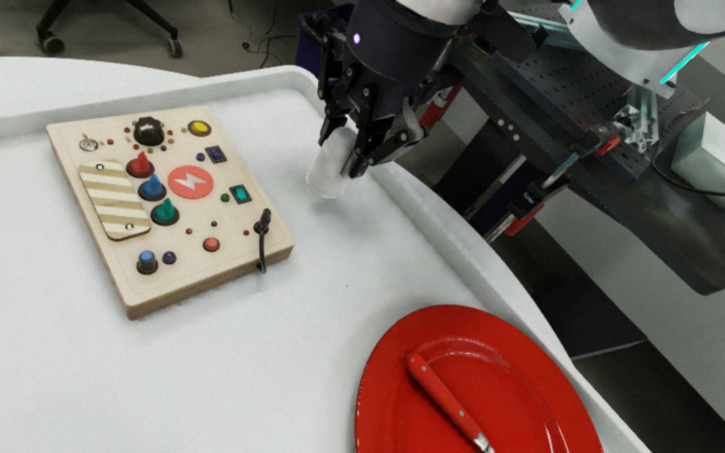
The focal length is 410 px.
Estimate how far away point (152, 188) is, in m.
0.35
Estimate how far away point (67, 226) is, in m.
0.35
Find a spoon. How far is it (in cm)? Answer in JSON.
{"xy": [422, 371], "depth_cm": 36.6}
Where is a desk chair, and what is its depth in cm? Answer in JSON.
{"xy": [49, 19], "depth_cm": 133.7}
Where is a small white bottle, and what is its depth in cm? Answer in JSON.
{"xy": [342, 140], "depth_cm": 38.6}
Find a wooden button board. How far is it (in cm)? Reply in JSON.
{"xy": [139, 202], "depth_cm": 34.5}
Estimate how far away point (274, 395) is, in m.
0.33
